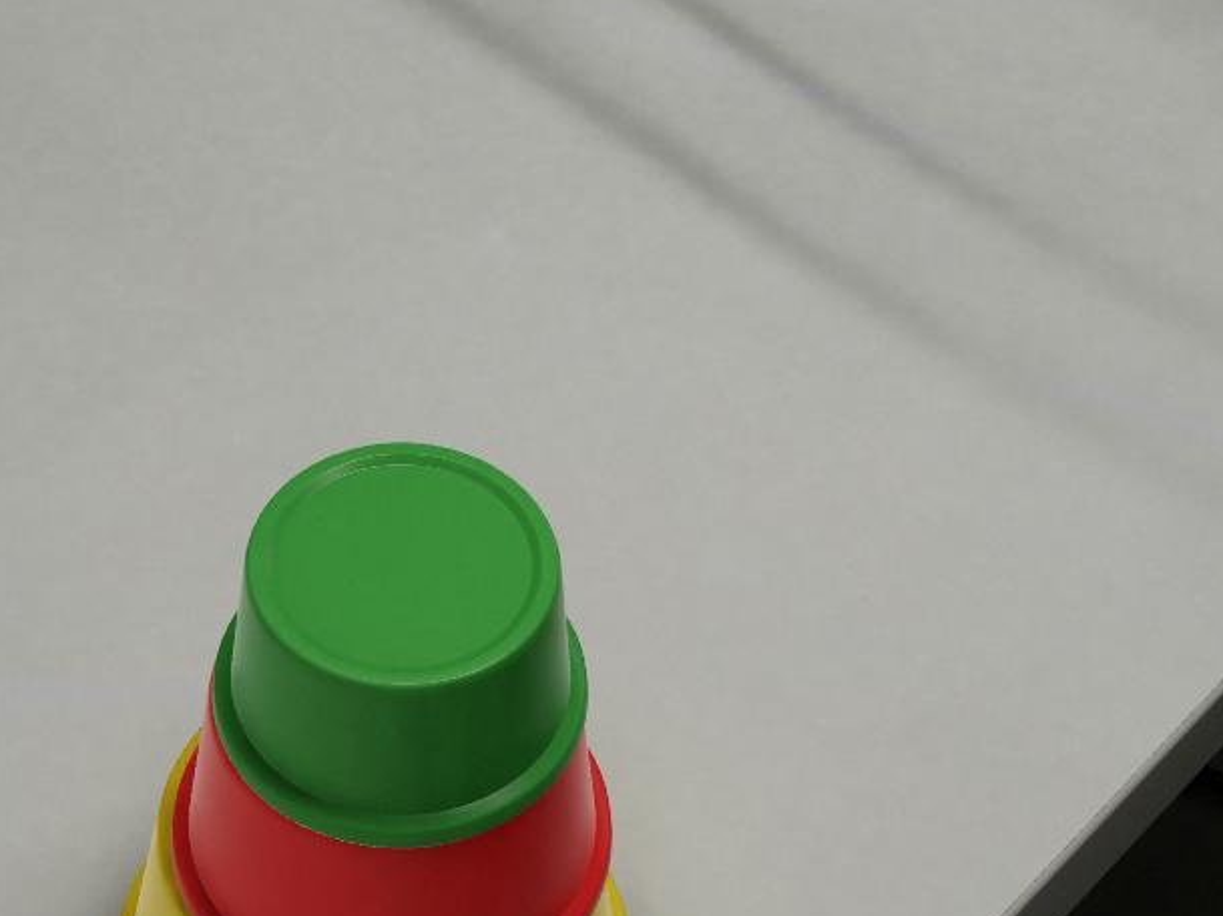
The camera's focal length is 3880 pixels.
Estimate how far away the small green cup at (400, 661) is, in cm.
57.3
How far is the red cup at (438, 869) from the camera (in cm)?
61.7
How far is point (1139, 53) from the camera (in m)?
0.817
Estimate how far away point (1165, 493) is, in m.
0.744
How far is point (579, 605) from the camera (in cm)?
71.3
